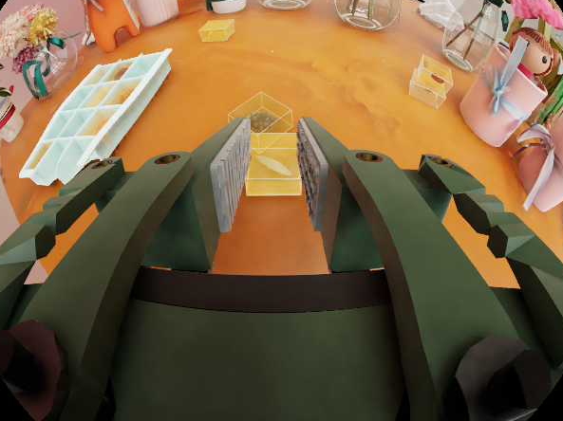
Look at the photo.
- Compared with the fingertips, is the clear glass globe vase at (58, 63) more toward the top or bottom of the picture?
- Top
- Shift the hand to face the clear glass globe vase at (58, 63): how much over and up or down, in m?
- 0.295 metres left, then 0.105 metres up
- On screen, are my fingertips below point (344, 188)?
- No
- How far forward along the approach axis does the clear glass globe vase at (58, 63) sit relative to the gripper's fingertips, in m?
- Approximately 0.119 metres
